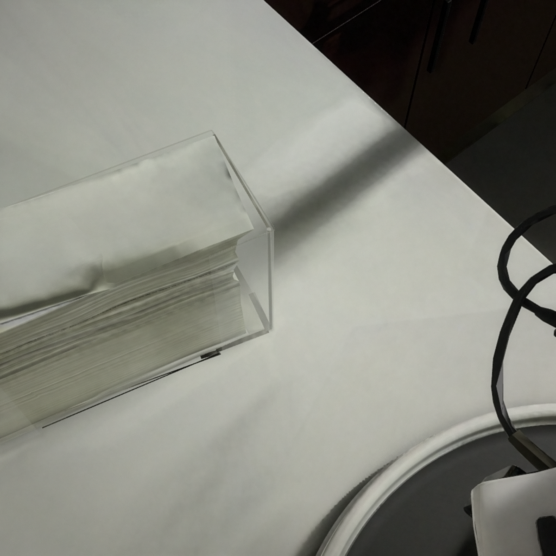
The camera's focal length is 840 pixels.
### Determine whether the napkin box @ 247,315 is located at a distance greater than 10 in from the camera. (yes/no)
Yes.

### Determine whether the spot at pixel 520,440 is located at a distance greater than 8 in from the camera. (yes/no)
Yes.

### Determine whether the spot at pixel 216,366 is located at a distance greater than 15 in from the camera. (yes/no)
Yes.

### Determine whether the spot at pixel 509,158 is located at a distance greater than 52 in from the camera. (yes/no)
Yes.

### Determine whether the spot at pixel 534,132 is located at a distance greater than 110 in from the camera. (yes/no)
No.

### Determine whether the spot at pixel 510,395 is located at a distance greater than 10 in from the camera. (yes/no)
Yes.

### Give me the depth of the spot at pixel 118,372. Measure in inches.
27.2

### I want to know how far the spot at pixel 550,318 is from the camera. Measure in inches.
19.1

